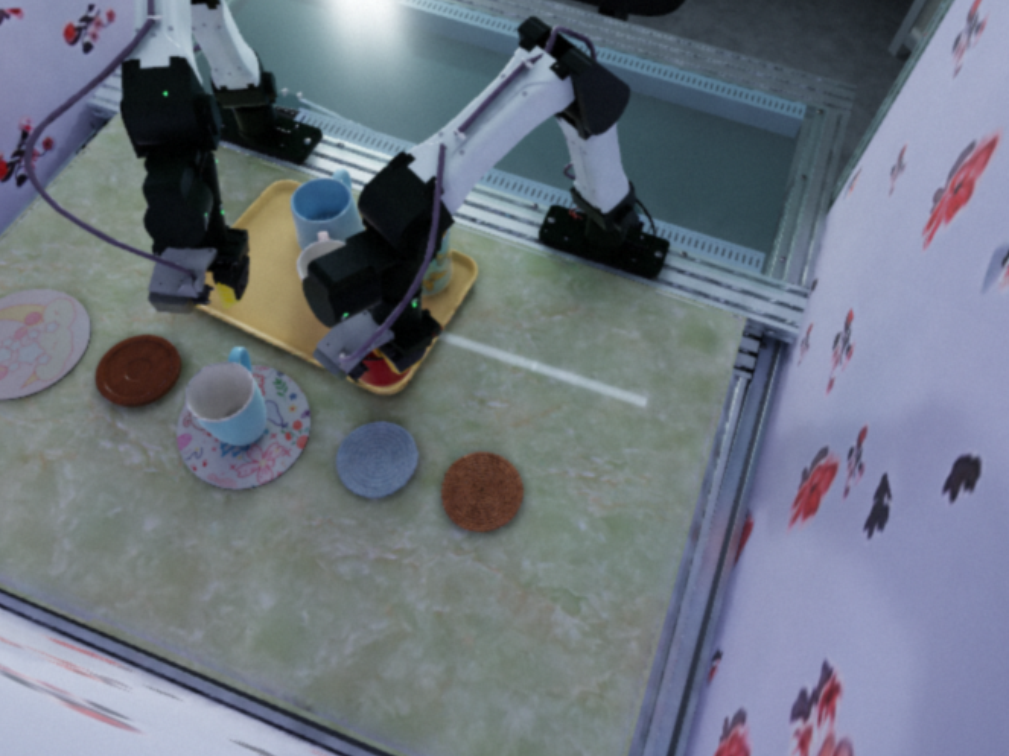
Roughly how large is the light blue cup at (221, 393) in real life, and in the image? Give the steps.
True span ≈ 11.0 cm
Opposite edges: (212, 363), (238, 445)
Span in the image = √((238 − 212)² + (445 − 363)²) = 86 px
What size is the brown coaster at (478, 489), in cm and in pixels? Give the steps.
True span ≈ 10.6 cm
Opposite edges: (441, 492), (523, 492)
Span in the image = 523 − 441 = 82 px
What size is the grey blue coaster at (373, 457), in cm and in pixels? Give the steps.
True span ≈ 10.5 cm
Opposite edges: (341, 477), (414, 441)
Span in the image = √((414 − 341)² + (477 − 441)²) = 81 px
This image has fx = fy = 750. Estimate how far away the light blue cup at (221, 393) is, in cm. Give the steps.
Distance = focal length × true span ÷ span in the image = 750 × 11.0 ÷ 86 = 95.9 cm
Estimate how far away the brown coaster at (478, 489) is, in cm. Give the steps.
Distance = focal length × true span ÷ span in the image = 750 × 10.6 ÷ 82 = 97.0 cm
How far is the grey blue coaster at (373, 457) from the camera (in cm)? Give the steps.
Distance = focal length × true span ÷ span in the image = 750 × 10.5 ÷ 81 = 97.2 cm
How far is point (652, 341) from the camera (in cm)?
110.5
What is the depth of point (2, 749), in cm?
18.2
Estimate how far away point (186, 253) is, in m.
0.84
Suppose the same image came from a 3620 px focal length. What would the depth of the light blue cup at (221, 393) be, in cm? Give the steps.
Distance = focal length × true span ÷ span in the image = 3620 × 11.0 ÷ 86 = 463.0 cm
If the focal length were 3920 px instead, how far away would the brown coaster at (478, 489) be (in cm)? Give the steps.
Distance = focal length × true span ÷ span in the image = 3920 × 10.6 ÷ 82 = 506.7 cm
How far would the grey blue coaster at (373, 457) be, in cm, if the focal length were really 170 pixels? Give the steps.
Distance = focal length × true span ÷ span in the image = 170 × 10.5 ÷ 81 = 22.0 cm
